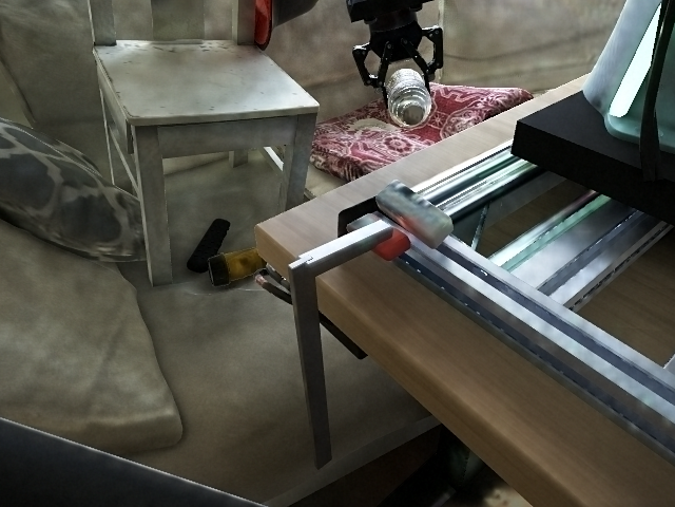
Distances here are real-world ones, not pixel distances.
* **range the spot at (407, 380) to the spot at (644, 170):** 17.6 centimeters
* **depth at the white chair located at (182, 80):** 75.3 centimeters
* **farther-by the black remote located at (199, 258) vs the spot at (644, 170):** 59.6 centimeters
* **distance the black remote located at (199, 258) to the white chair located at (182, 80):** 28.6 centimeters
